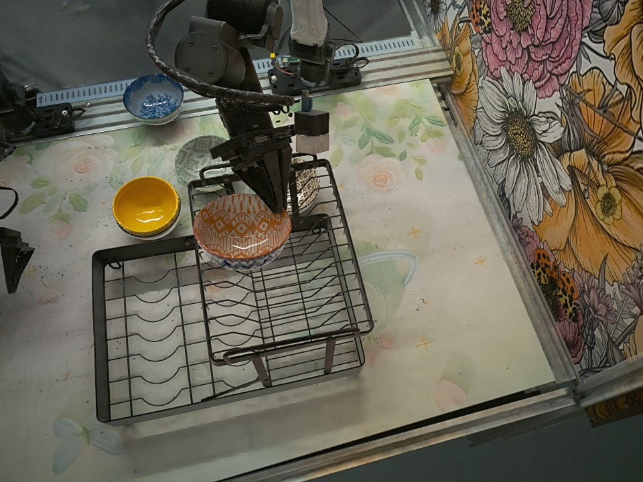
Input: Does the patterned bowl @ 260,236 lie farther from the camera than the yellow bowl @ 159,201? Return a boolean.
Output: false
Input: The point at 599,418 or the point at 487,118, farther from camera?
Output: the point at 487,118
Input: Compared with the point at 17,309, is the point at 291,70 farther from the camera? Return a boolean.
Output: true
Input: What's the depth of the black dish rack @ 98,294 in this frame?
Output: ~88.8 cm
Input: Could you work out the distance between the patterned bowl @ 260,236 and the black dish rack @ 98,294?
Output: ~35.7 cm
Input: What's the depth of the point at 359,152 in this frame?
Output: ~108.2 cm
Input: Estimate depth: the point at 57,158.
Output: ~107.1 cm
Input: how far away is the point at 494,256 from the camera in this shot
Output: ~97.9 cm
